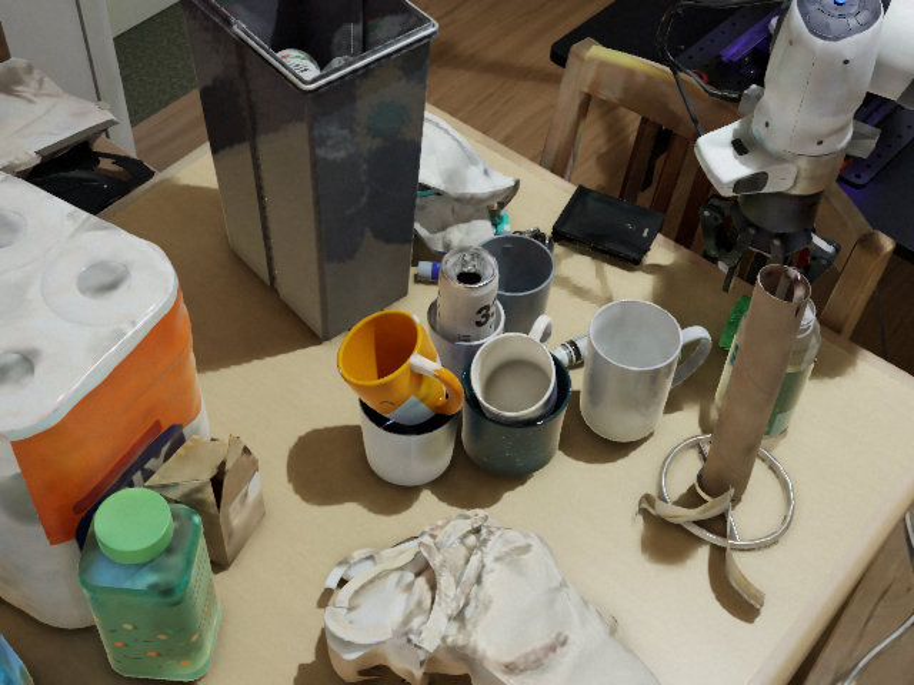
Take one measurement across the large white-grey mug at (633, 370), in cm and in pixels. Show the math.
Physical size ≈ 14.3 cm
Endpoints: (601, 436), (664, 308)
Size in pixels = √((664 − 601)² + (436 − 308)²) = 143 px
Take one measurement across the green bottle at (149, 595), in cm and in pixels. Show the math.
Physical size ≈ 10.8 cm
Endpoints: (89, 609), (214, 581)
Size in pixels = √((214 − 89)² + (609 − 581)²) = 128 px
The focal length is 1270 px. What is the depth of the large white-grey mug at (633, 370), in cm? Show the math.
Distance = focal length × physical size / size in pixels = 1270 × 14.3 / 143 = 127.0 cm
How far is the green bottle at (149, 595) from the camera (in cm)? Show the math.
Distance = focal length × physical size / size in pixels = 1270 × 10.8 / 128 = 107.2 cm
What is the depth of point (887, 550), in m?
2.110
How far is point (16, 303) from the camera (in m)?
0.976
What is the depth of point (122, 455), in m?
1.022
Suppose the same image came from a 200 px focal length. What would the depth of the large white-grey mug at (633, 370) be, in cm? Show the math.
Distance = focal length × physical size / size in pixels = 200 × 14.3 / 143 = 20.0 cm
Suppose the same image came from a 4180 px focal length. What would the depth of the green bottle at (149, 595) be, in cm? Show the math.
Distance = focal length × physical size / size in pixels = 4180 × 10.8 / 128 = 352.7 cm
